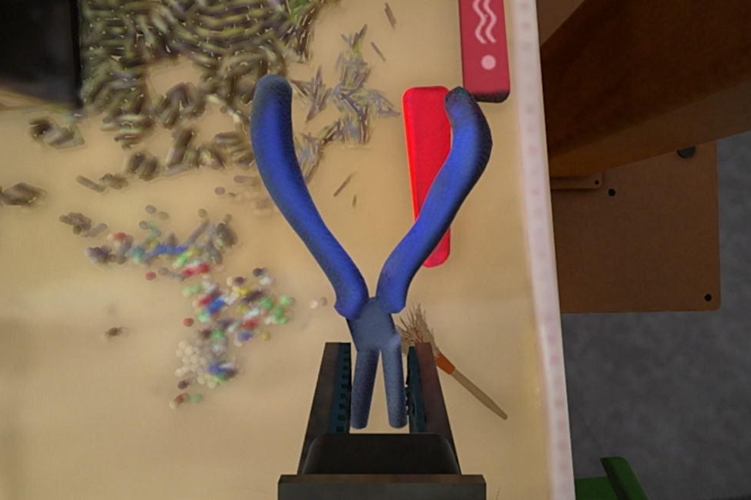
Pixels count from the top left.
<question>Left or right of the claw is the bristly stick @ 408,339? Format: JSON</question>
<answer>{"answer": "right"}</answer>
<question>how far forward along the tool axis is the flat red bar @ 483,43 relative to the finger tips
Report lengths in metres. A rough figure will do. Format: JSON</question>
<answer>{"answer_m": 0.09}</answer>
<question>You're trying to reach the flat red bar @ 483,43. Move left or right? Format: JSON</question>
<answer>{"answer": "right"}</answer>
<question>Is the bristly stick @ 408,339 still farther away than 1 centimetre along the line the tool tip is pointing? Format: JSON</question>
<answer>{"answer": true}</answer>
